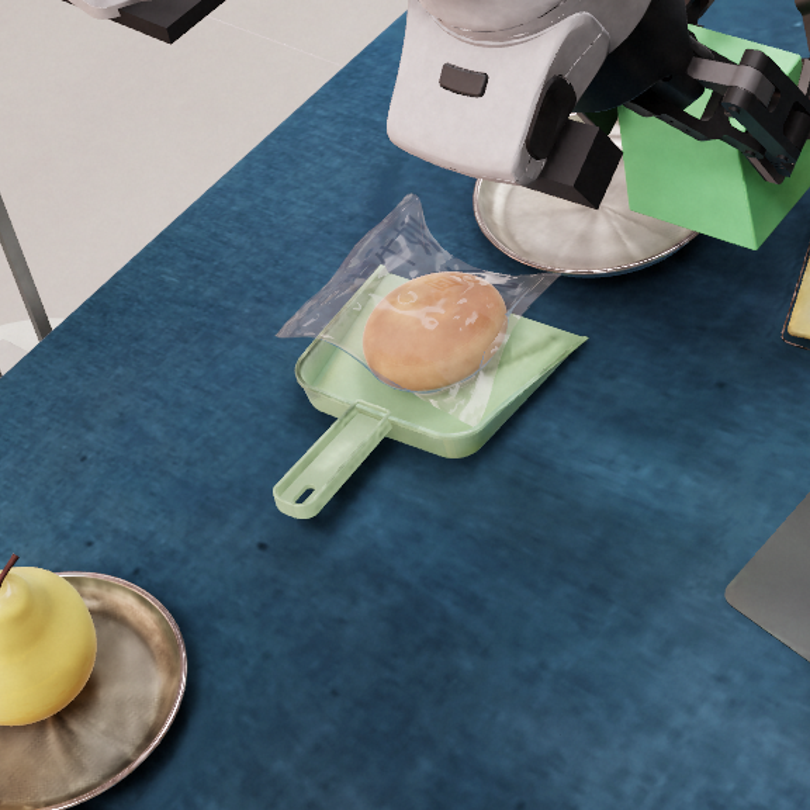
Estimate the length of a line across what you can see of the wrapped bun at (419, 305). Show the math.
Actual size ≈ 10.0 cm
Edges: (341, 263), (503, 350)
Size in the image = √((503 − 341)² + (350 − 263)²) = 184 px
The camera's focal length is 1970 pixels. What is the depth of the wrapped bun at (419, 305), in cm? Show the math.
Distance = focal length × actual size ÷ size in the image = 1970 × 10.0 ÷ 184 = 107.1 cm
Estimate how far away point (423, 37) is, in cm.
76.0
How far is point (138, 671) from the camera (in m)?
0.932
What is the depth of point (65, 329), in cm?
110.6
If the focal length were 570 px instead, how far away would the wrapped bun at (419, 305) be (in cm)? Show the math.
Distance = focal length × actual size ÷ size in the image = 570 × 10.0 ÷ 184 = 31.0 cm
